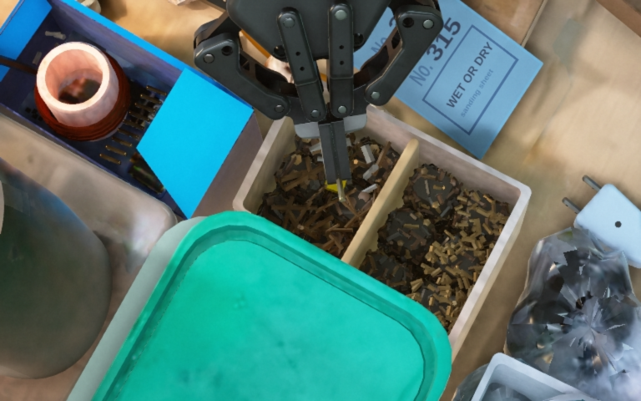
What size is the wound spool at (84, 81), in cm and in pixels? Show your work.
Real size ≈ 5.6 cm
Edge pixels: (73, 140), (92, 45)
Size in the image = √((92 − 73)² + (140 − 45)²) = 97 px
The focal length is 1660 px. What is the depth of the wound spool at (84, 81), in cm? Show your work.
Depth = focal length × real size / size in the image = 1660 × 5.6 / 97 = 95.8 cm
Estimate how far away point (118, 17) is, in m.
1.023
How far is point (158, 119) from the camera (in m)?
0.888
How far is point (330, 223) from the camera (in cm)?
93.1
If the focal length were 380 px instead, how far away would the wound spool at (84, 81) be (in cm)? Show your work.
Depth = focal length × real size / size in the image = 380 × 5.6 / 97 = 21.9 cm
